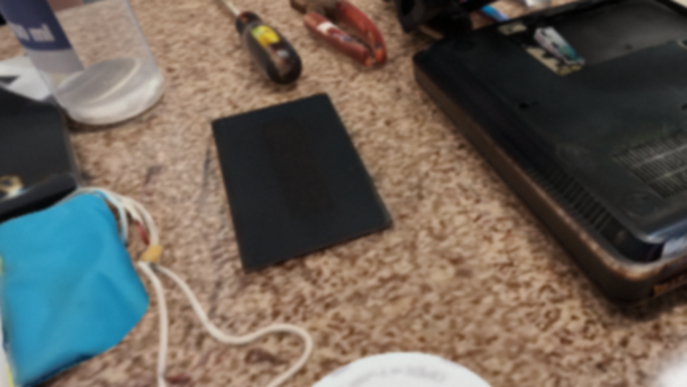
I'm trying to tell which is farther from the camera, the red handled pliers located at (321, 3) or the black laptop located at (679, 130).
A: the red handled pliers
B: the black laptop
A
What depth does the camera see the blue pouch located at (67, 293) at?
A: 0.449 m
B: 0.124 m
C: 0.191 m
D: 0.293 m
D
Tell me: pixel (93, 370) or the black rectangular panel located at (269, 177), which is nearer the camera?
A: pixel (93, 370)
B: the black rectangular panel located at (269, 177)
A
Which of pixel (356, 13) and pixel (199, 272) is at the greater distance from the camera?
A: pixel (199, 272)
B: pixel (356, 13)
B
